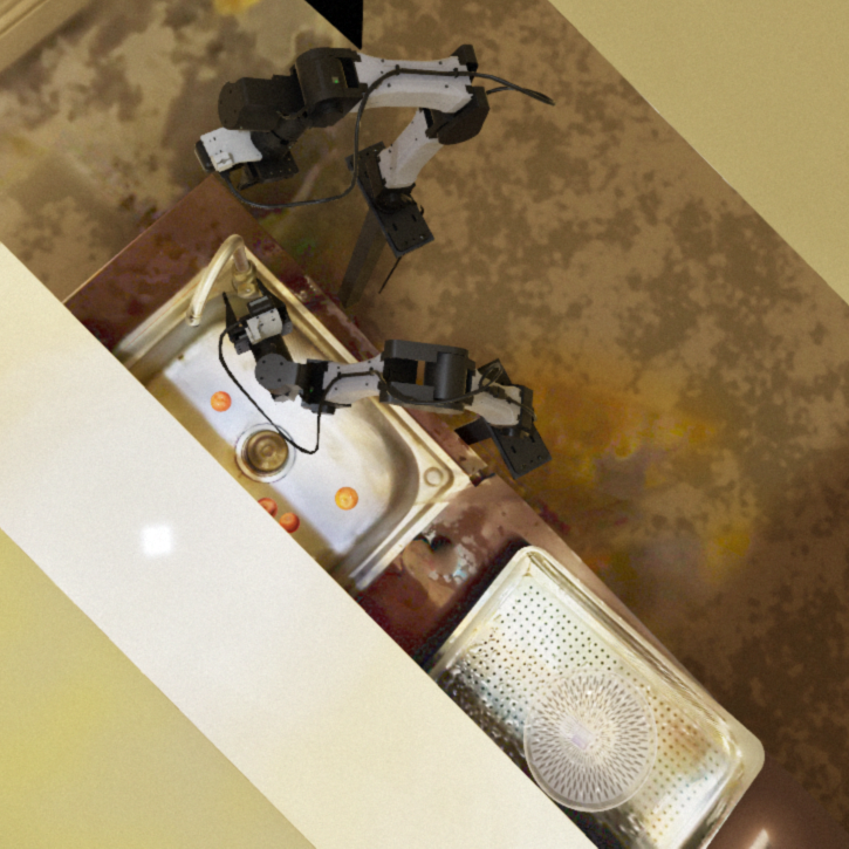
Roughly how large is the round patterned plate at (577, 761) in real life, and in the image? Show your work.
Actual size ≈ 23.9 cm
Edge pixels: (590, 667), (590, 811)
Size in the image = 811 − 667 = 144 px
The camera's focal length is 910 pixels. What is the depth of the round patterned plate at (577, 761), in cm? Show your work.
Distance from the camera = focal length × actual size ÷ size in the image = 910 × 23.9 ÷ 144 = 151.0 cm
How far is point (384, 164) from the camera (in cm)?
151.7
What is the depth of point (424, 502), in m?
1.634
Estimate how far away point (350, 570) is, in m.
1.624
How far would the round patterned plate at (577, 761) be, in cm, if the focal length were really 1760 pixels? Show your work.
Distance from the camera = focal length × actual size ÷ size in the image = 1760 × 23.9 ÷ 144 = 292.1 cm
